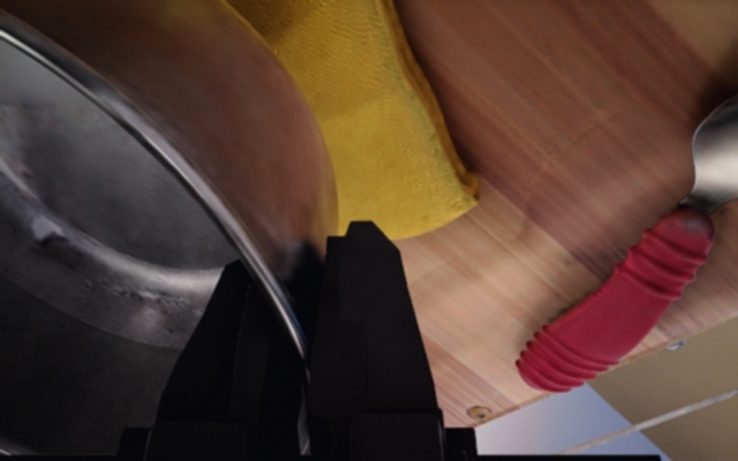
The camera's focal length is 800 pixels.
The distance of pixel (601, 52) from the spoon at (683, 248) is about 5.4 centimeters.
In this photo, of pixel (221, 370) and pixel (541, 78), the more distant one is pixel (541, 78).
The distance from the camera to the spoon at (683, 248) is 19.6 centimeters.
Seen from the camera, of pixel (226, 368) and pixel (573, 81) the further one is pixel (573, 81).
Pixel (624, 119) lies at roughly 18.8 centimeters from the camera.
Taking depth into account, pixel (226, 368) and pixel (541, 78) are 10.8 centimeters apart.
